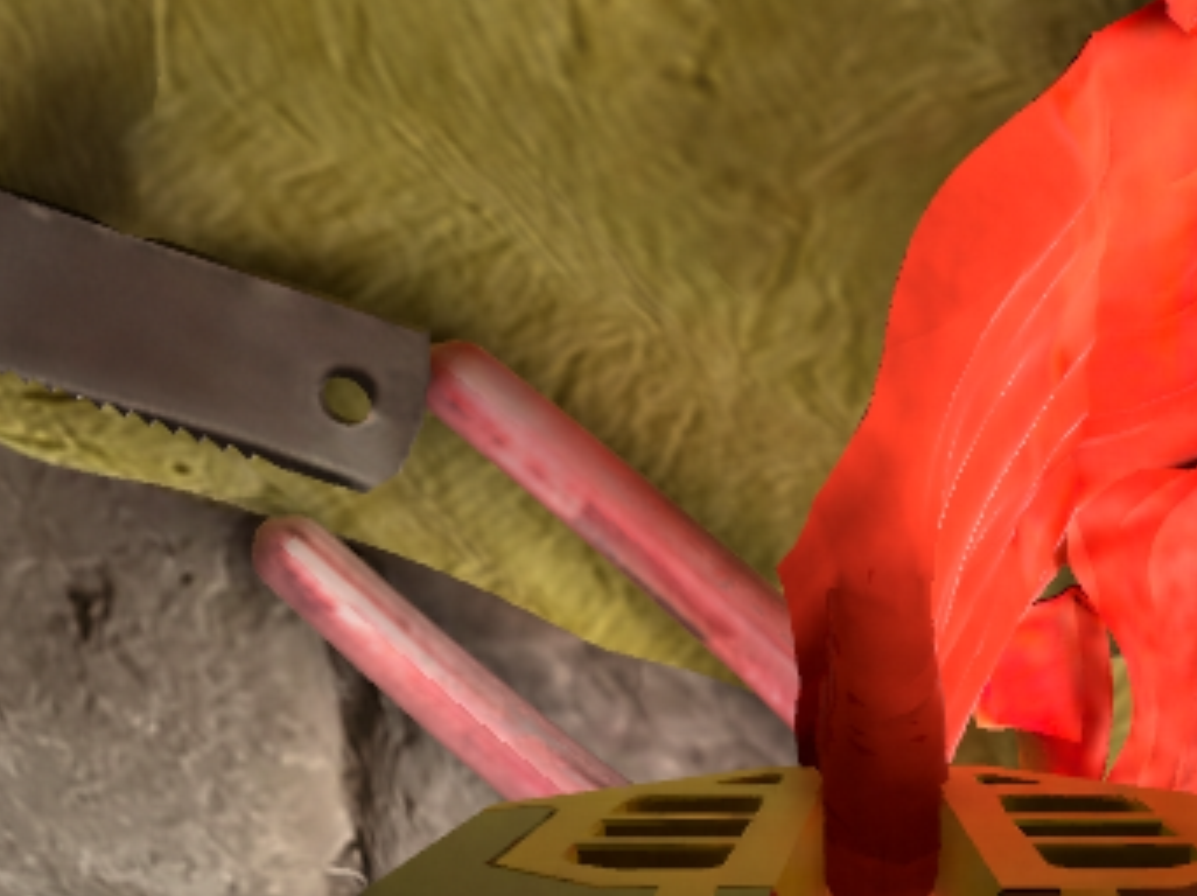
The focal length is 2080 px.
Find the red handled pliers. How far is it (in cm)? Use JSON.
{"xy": [551, 474], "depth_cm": 29.8}
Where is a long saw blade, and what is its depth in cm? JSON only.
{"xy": [57, 267], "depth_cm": 30.1}
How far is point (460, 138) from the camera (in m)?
0.280
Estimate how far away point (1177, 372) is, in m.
0.228
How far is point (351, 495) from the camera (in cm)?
32.5
